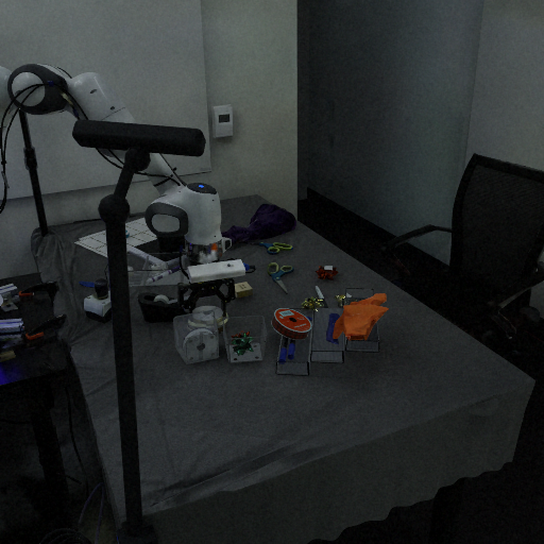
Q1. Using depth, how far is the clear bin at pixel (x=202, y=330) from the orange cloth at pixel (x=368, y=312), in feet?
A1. 1.3 ft

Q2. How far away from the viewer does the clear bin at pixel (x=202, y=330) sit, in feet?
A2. 4.5 ft

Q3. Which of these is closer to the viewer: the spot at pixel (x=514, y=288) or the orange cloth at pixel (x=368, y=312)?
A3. the orange cloth at pixel (x=368, y=312)

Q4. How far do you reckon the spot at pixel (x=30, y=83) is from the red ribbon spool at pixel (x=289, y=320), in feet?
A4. 2.6 ft

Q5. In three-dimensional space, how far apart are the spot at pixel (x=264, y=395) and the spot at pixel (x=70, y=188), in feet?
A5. 4.4 ft

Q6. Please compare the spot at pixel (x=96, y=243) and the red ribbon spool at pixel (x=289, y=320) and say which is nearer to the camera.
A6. the red ribbon spool at pixel (x=289, y=320)

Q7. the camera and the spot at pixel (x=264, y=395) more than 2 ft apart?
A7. yes

